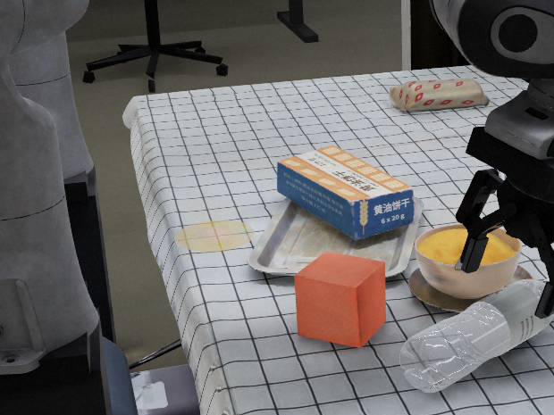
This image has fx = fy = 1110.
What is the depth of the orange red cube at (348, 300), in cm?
118.2
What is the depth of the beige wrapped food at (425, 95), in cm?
190.1
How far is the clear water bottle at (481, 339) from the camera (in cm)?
104.8
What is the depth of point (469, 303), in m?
1.189
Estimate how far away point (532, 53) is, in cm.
93.4
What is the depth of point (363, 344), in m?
1.112
